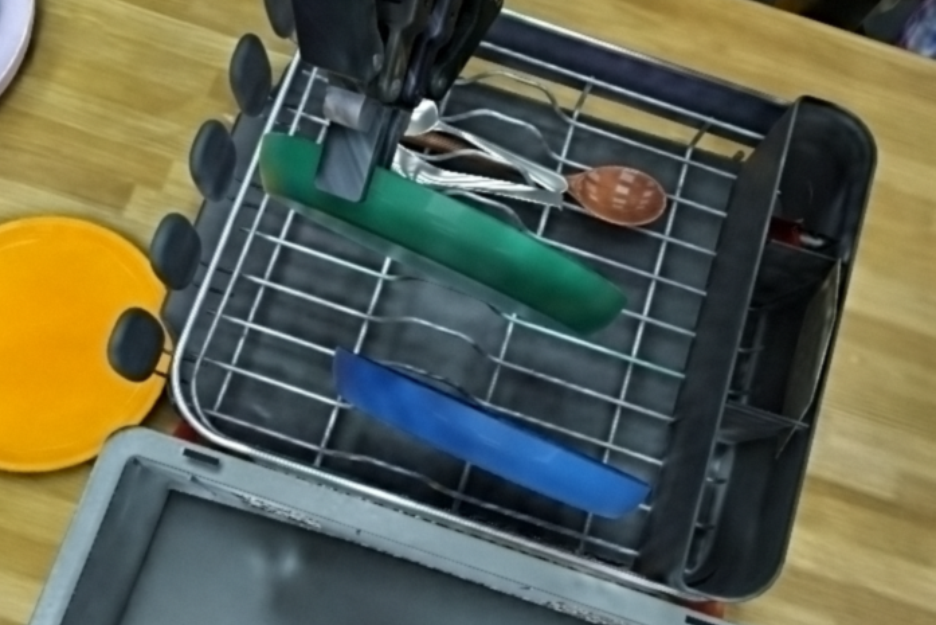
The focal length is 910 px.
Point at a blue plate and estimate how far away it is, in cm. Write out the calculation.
Location: (433, 417)
Edges: (333, 372), (636, 506)
Size in the image = sqrt((636 - 333)^2 + (506 - 372)^2) = 331 px
Actual size ≈ 16.4 cm
Distance = focal length * actual size / size in the image = 910 * 16.4 / 331 = 45.1 cm
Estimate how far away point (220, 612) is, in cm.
59.3
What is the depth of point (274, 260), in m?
0.600
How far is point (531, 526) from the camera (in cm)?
58.9
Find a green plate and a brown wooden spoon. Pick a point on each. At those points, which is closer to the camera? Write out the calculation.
Green plate: at (468, 231), depth ≈ 34.0 cm
Brown wooden spoon: at (627, 207), depth ≈ 62.4 cm
Compare the depths: 34.0 < 62.4
Closer to the camera: green plate
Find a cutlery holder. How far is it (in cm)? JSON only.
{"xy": [751, 432], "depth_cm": 54.5}
